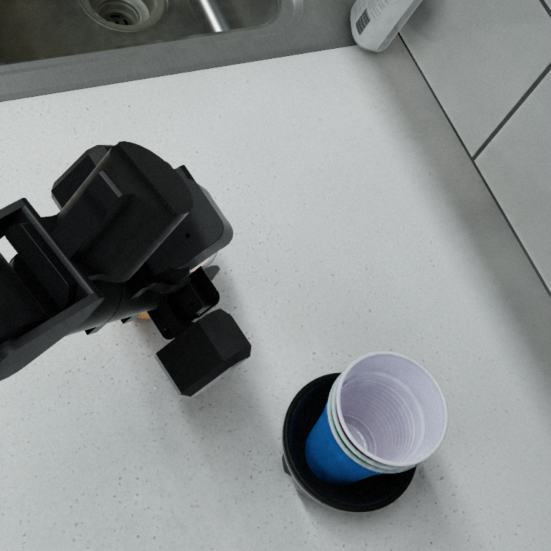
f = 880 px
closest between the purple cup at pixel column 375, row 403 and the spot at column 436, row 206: The purple cup at pixel column 375, row 403.
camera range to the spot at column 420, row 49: 1.06 meters.
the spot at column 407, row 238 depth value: 0.95 meters.
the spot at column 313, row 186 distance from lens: 0.95 meters.
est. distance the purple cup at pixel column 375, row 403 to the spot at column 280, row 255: 0.20 meters.
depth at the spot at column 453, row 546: 0.80 meters.
